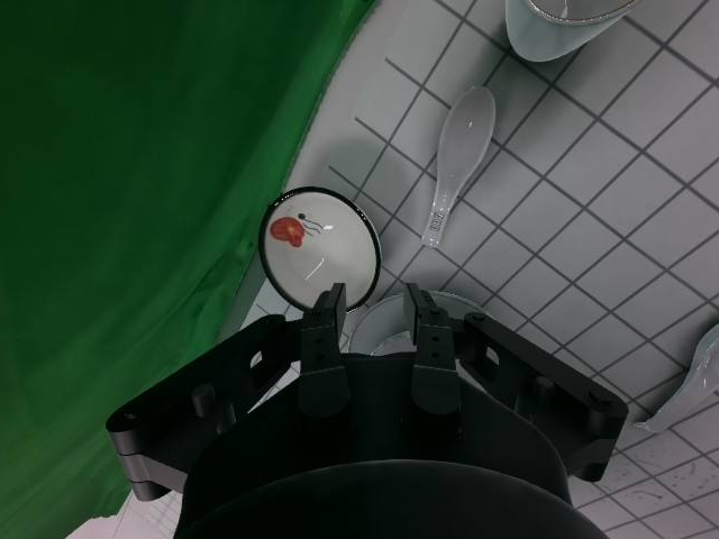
Find which of the spot at pixel (312,291) and the spot at pixel (8,19) lies farther from the camera. Answer: The spot at pixel (312,291)
Find which of the white bowl at (324,226) and the spot at pixel (58,148) lies farther from the camera. Answer: The white bowl at (324,226)
Find which of the spot at pixel (429,332) and the spot at pixel (500,29) lies farther from the camera. Answer: The spot at pixel (500,29)
